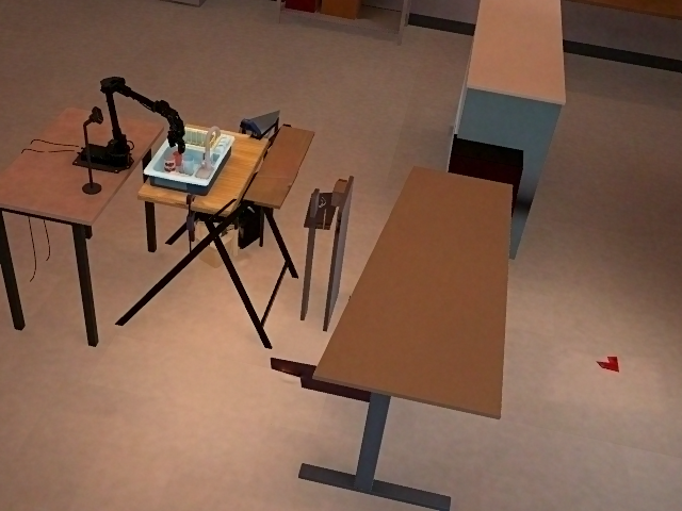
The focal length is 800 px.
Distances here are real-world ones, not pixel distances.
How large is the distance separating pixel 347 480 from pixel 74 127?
6.436 ft

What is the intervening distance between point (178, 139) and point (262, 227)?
3.287 ft

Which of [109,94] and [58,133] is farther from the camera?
[58,133]

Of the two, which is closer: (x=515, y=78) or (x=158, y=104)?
(x=158, y=104)

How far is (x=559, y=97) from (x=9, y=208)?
248.4 cm

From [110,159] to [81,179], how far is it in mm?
152

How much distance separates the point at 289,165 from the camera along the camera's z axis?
10.967 ft

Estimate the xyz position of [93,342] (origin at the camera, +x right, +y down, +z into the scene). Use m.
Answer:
(-1.098, 0.385, 3.545)

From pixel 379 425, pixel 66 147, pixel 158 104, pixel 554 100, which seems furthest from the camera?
pixel 554 100

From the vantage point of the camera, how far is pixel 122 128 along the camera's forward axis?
3.63 m

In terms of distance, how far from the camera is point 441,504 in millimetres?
3085

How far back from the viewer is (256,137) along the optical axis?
3.62m

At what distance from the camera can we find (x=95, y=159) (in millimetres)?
3364

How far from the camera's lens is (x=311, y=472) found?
123.53 inches

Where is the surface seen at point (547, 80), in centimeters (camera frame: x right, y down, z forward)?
(100.7, -85.6, 390.5)

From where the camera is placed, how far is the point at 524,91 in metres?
3.79

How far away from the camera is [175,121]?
3.18 m

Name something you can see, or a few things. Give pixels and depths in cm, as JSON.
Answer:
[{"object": "blue basin", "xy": [204, 192], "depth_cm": 322.1}, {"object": "toy", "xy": [207, 157], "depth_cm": 319.2}]
